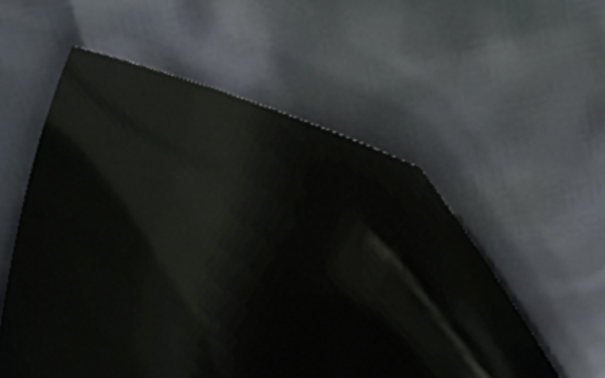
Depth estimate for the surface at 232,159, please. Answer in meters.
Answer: Around 0.164m
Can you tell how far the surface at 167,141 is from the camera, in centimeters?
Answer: Around 16.6cm
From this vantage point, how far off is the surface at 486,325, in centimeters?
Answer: Around 16.2cm
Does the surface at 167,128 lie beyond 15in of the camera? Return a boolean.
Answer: False
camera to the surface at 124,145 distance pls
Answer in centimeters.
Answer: Around 16.8cm
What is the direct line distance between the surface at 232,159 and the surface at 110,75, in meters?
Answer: Around 0.032m
